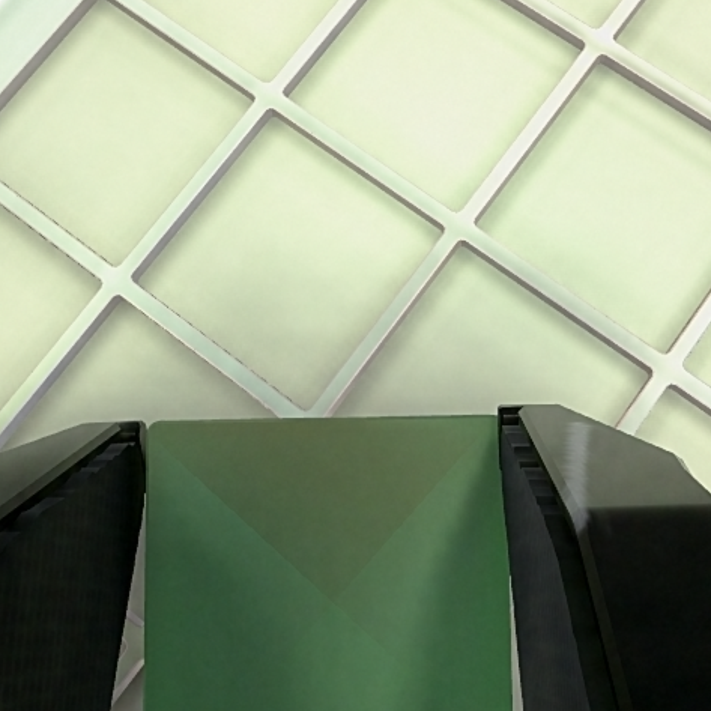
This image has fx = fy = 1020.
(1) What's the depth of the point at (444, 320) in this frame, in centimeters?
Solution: 12 cm
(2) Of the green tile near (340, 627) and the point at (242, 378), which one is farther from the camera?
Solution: the point at (242, 378)
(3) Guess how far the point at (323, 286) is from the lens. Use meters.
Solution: 0.13 m
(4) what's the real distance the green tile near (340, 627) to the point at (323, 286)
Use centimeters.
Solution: 6 cm
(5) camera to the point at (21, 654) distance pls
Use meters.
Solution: 0.05 m
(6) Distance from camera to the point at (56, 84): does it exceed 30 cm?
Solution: no
